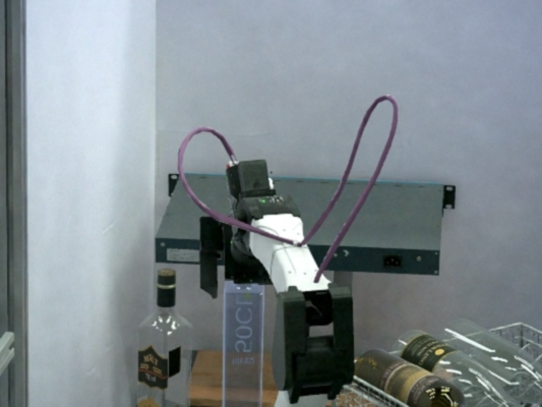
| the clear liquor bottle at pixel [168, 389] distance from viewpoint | 310 cm. |
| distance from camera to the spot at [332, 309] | 258 cm. |
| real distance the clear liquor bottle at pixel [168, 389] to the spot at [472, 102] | 72 cm. |
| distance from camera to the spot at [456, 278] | 348 cm. |
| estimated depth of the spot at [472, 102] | 338 cm. |
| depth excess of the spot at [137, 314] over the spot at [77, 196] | 46 cm. |
